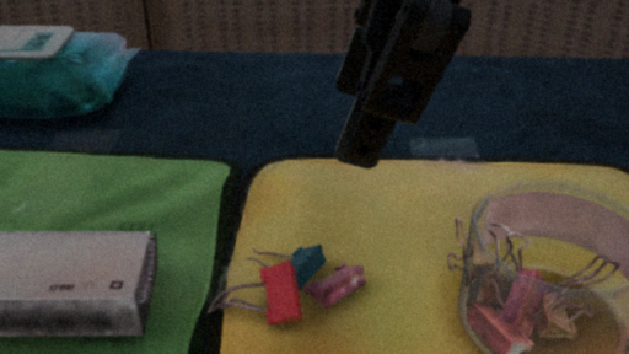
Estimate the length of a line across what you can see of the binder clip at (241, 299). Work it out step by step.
Actual span ≈ 4.9 cm
Endpoints: (211, 304), (298, 290)
Span in pixels = sqrt((298 - 211)^2 + (304 - 290)^2) = 88 px
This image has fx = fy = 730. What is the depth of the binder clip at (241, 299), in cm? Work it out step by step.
Depth = focal length * actual span / span in pixels = 730 * 4.9 / 88 = 40.6 cm
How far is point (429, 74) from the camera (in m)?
0.295
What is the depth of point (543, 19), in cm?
112.7
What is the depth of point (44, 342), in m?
0.396
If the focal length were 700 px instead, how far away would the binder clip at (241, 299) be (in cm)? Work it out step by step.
Depth = focal length * actual span / span in pixels = 700 * 4.9 / 88 = 39.0 cm
